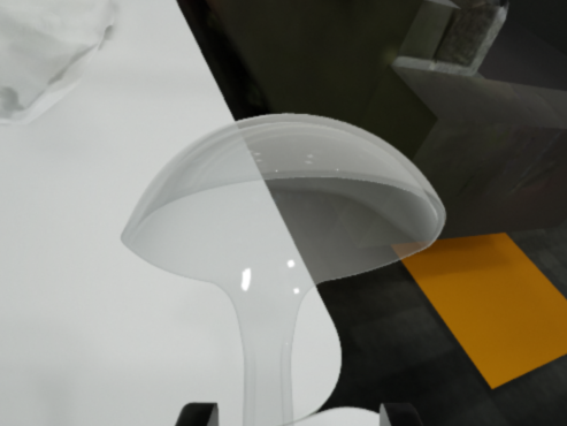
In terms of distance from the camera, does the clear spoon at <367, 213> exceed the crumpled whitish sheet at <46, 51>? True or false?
False.
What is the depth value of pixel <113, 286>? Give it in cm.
25.9 centimetres.
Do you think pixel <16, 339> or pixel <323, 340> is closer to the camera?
Pixel <16, 339>.
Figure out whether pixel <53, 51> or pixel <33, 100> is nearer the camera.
Pixel <33, 100>.
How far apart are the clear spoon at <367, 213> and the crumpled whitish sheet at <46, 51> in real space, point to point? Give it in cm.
40.9 centimetres.
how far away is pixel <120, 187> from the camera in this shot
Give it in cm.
31.6 centimetres.
